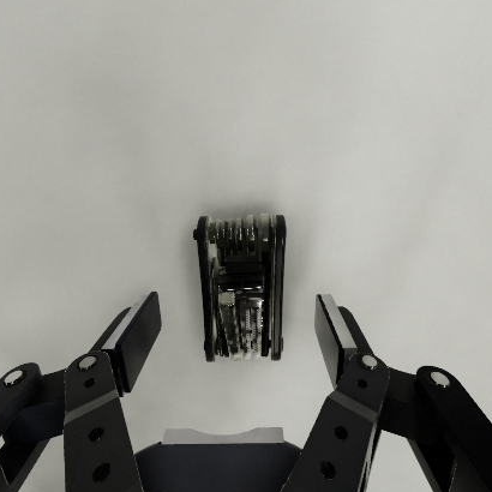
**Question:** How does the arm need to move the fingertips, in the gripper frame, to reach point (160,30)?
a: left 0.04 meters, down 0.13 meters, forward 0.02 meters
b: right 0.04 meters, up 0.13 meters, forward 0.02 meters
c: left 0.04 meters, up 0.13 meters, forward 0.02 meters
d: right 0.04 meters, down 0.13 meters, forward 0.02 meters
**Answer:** c

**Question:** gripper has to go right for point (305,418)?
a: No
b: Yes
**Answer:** b

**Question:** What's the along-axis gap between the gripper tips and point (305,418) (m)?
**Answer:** 0.02 meters

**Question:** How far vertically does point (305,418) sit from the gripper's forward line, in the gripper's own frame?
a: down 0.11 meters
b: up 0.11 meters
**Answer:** a

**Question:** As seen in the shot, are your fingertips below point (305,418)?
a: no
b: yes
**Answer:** a

